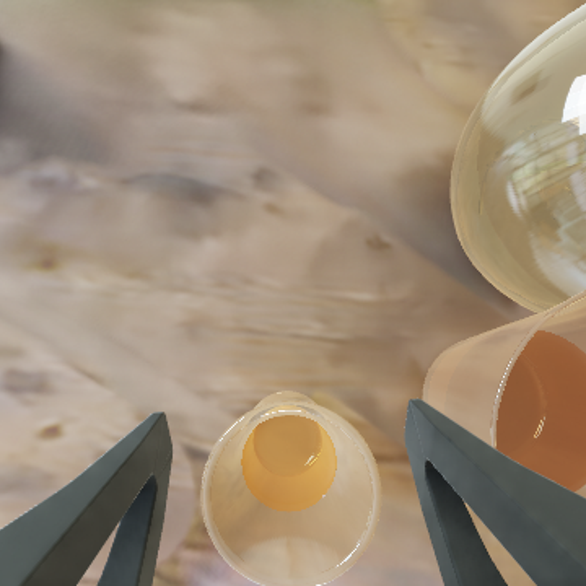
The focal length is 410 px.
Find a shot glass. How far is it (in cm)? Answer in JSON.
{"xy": [290, 498], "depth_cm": 12.9}
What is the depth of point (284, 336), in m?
0.18
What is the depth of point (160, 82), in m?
0.19
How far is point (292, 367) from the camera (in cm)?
17.5
